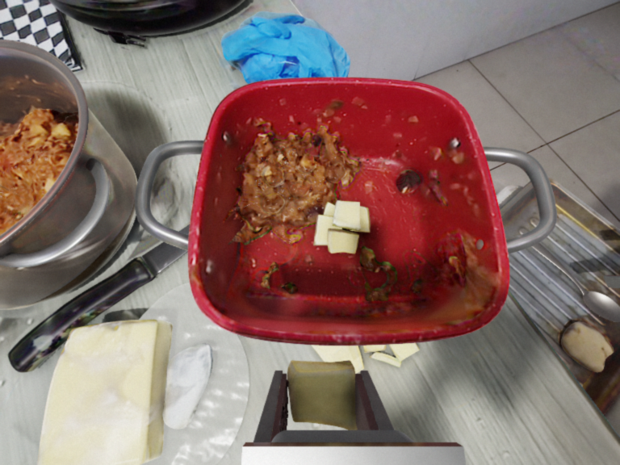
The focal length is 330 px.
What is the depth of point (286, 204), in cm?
35.3
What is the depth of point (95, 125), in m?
0.299
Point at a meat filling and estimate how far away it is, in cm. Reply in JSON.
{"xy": [249, 206], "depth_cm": 34.6}
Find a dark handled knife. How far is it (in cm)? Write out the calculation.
Pixel: (45, 333)
Edge pixels: (86, 290), (102, 312)
Size in pixels = √((102 - 86)² + (312 - 290)²) = 27 px
Physical size ≈ 2.7 cm
Distance = focal length · physical size / size in pixels = 330 · 2.7 / 27 = 33.0 cm
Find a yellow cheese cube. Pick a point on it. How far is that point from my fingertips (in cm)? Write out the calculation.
Where the fingertips would meet: pixel (321, 392), depth ≈ 15.0 cm
Yellow cheese cube: pixel (322, 390), depth ≈ 14.5 cm
Ahead = object depth - fingertip depth = 14.5 - 15.0 = -0.5 cm
Right of the fingertips ≈ 0.0 cm
Down from the fingertips ≈ -0.4 cm
Total distance = √(ahead² + right² + down²) = √((-0.5)² + 0.0² + (-0.4)²) = 0.6 cm
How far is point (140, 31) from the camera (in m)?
0.468
